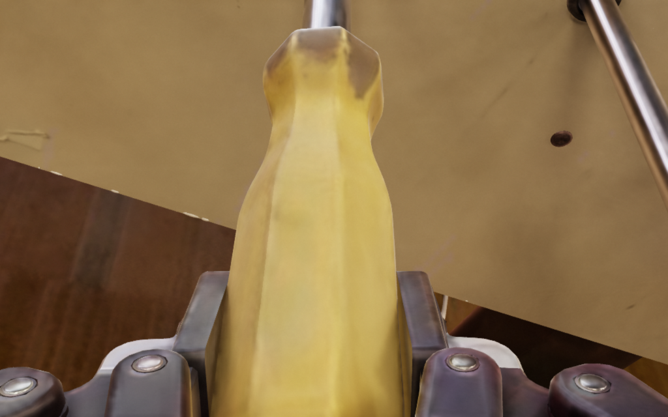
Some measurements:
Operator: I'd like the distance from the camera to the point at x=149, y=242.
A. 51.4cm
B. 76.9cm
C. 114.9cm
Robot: C
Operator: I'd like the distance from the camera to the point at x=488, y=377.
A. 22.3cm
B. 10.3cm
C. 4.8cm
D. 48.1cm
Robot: B
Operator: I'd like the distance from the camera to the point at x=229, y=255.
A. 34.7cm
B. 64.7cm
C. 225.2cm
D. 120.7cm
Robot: D
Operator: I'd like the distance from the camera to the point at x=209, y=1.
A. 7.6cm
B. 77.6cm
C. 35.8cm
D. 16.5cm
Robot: C
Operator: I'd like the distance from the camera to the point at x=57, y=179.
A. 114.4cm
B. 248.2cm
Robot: A
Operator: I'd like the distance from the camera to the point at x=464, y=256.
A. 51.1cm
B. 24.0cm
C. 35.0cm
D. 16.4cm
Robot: A
